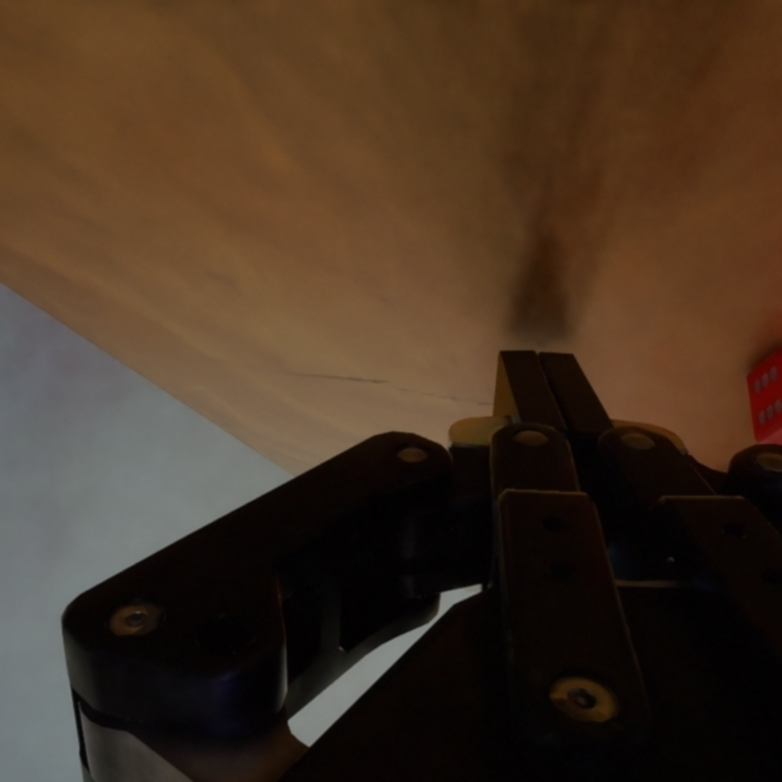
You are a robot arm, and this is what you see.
the point at <353, 695> up/down offset (gripper frame) (centimeters):
down: 34.3
the point at <353, 695> lateral displacement from the gripper axis (centimeters):
left: 5.2
remaining TCP advance to the point at <353, 695> (centimeters):
27.4
